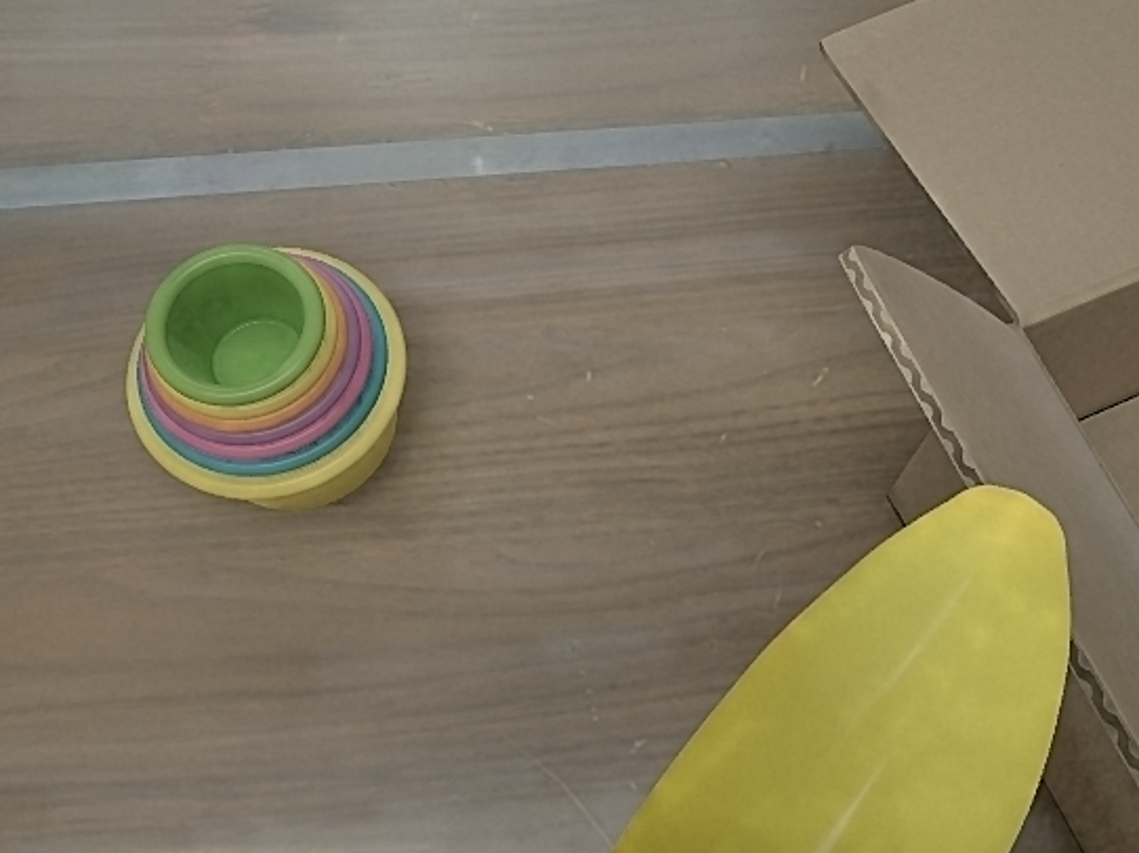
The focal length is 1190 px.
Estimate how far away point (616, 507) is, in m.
0.407
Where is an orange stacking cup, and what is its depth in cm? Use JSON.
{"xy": [297, 408], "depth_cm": 34.5}
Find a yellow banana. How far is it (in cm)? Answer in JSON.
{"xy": [927, 706], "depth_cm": 12.5}
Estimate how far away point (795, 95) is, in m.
0.475
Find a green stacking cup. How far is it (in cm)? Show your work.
Pixel: (221, 328)
Endpoints: (145, 324), (325, 324)
Size in the image = 325 - 145 = 180 px
Physical size ≈ 5.1 cm
Depth = focal length * physical size / size in the image = 1190 * 5.1 / 180 = 33.7 cm
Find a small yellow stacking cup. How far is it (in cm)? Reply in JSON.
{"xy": [238, 414], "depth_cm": 33.9}
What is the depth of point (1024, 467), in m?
0.208
